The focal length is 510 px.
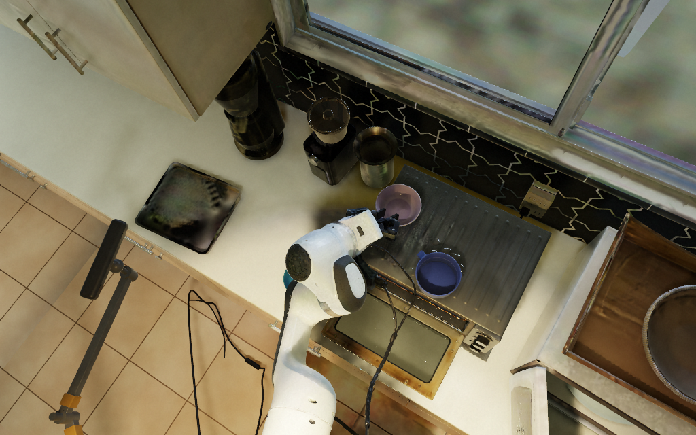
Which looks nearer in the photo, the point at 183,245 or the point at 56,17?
the point at 56,17

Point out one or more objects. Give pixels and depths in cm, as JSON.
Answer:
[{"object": "blue cup", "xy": [442, 281], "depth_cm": 122.8}, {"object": "dark baking tray", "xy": [174, 215], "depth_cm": 166.9}, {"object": "metal container", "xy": [381, 146], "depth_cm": 158.8}, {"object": "coffee grinder", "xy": [330, 123], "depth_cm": 144.1}]

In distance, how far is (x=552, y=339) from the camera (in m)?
1.132

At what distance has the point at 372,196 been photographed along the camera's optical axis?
1.634 m

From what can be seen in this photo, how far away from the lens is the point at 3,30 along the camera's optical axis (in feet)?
6.731

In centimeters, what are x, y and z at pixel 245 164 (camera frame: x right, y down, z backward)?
(-34.4, -17.7, -171.9)

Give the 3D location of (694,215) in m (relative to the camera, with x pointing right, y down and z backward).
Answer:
(0.802, -0.004, -1.179)

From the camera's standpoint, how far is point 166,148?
177.1 cm

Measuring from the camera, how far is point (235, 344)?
2.426 metres

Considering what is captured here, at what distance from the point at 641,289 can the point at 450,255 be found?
42.7cm

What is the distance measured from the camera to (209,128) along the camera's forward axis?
1.786 meters

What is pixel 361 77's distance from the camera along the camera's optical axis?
1406 mm

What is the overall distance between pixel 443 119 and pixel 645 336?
68.7 cm

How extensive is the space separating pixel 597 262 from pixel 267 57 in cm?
109.5

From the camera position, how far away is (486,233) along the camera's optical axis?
1287 millimetres

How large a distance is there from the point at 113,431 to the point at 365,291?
1914 mm

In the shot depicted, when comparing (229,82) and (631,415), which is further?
(229,82)

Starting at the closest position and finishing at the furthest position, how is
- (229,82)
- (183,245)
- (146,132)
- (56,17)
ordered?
(56,17), (229,82), (183,245), (146,132)
